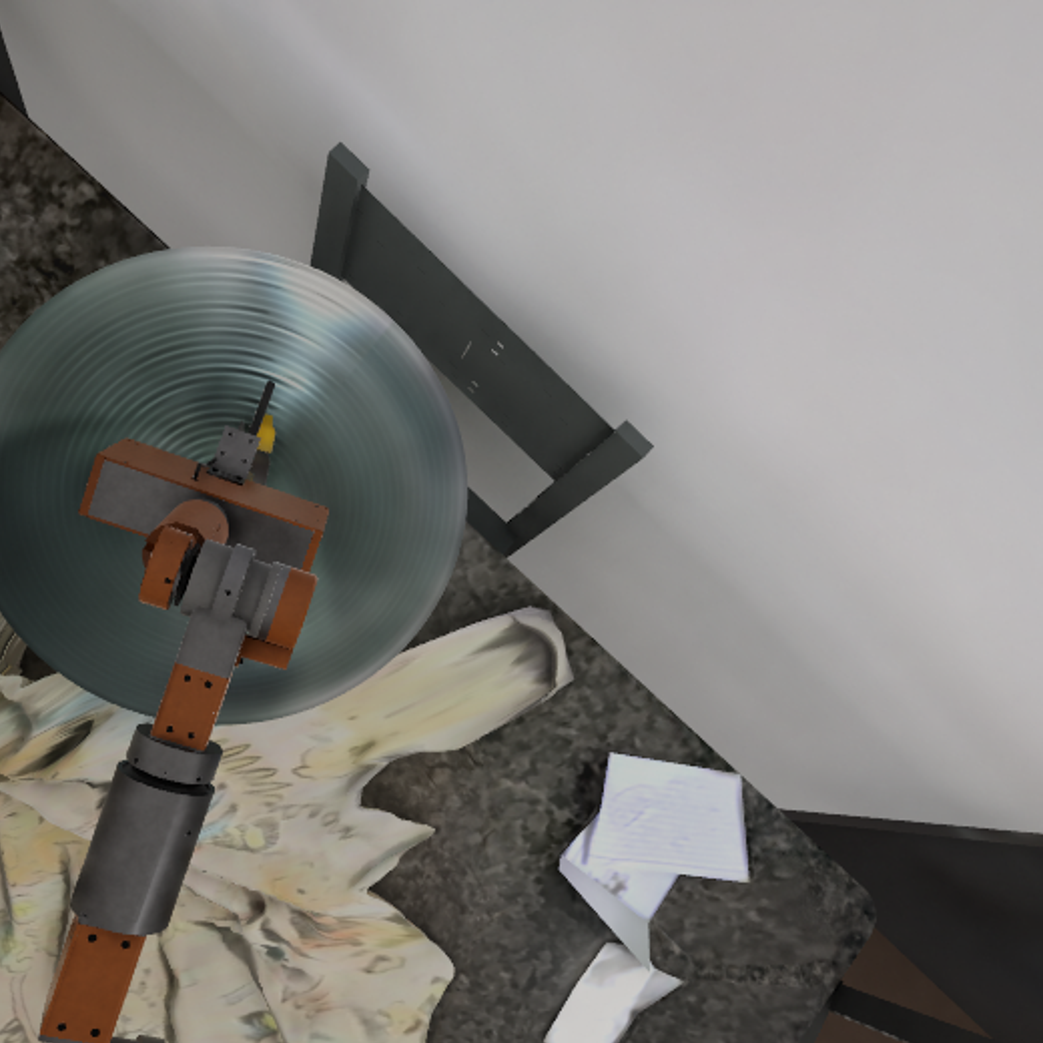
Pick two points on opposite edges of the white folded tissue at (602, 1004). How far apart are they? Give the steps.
Actual size ≈ 6.8 cm
Opposite edges: (575, 985), (631, 1024)
Size in the image = √((631 - 575)² + (1024 - 985)²) = 68 px
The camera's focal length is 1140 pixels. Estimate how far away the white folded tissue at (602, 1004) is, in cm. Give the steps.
Depth = focal length · actual size / size in the image = 1140 · 6.8 / 68 = 114.0 cm
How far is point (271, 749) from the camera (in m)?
0.982
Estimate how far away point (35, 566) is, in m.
0.893
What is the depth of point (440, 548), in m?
0.957
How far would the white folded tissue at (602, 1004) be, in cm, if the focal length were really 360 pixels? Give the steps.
Depth = focal length · actual size / size in the image = 360 · 6.8 / 68 = 36.0 cm
